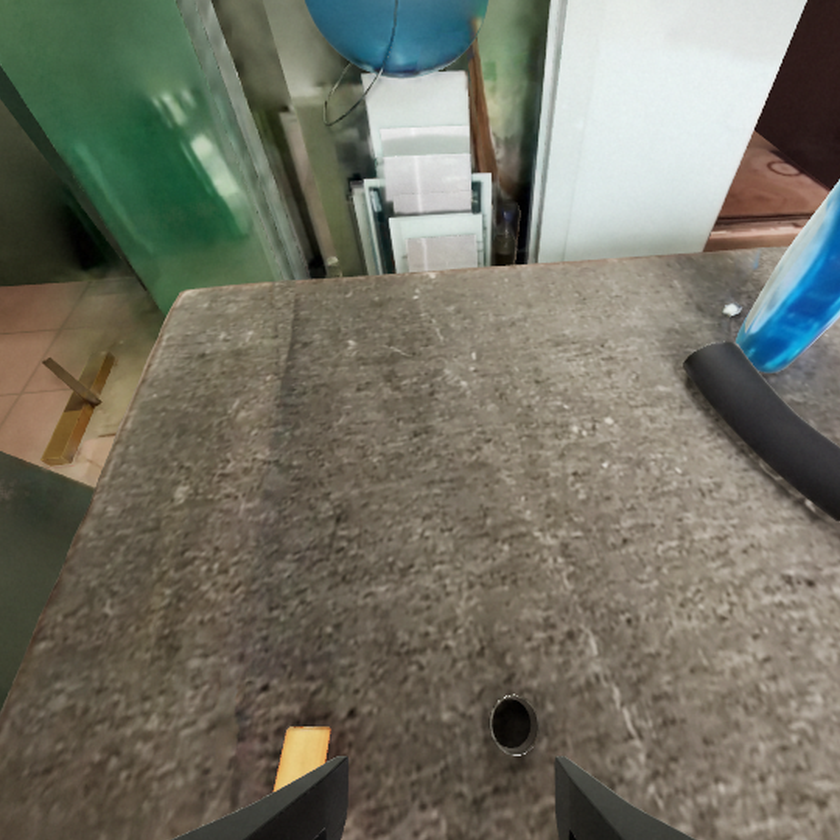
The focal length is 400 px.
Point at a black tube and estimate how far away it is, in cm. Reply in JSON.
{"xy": [725, 363], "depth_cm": 26.6}
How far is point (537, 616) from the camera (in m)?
0.205
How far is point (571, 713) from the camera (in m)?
0.182
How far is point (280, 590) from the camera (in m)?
0.210
